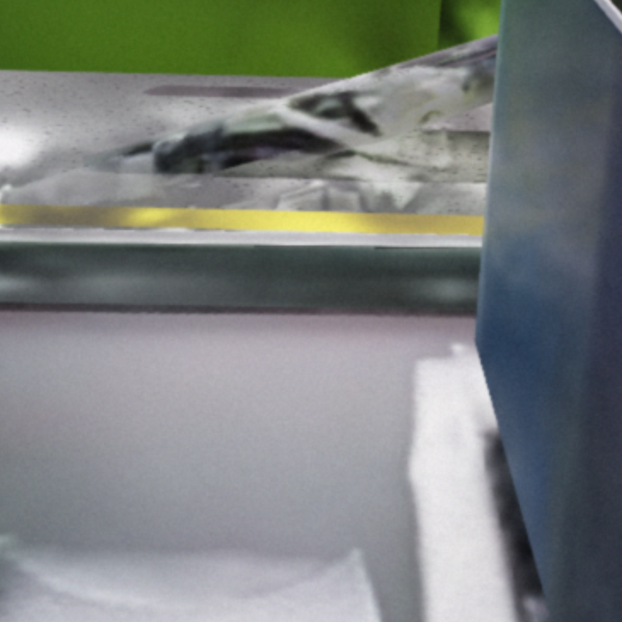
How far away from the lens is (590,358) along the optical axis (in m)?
0.214

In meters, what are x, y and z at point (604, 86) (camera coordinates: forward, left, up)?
(0.208, -0.044, 0.033)

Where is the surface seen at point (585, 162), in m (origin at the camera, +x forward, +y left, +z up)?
(0.220, -0.043, 0.023)

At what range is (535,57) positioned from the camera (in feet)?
0.861

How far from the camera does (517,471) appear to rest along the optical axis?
278 mm

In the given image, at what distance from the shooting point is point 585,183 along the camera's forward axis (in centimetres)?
22.0

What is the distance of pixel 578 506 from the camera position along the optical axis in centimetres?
22.2

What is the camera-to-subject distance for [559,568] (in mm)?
235

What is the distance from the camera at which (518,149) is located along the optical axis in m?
0.279

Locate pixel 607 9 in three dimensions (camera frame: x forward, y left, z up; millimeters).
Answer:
(207, -44, 45)

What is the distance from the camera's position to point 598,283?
21.0 centimetres

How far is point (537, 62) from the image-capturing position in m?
0.261
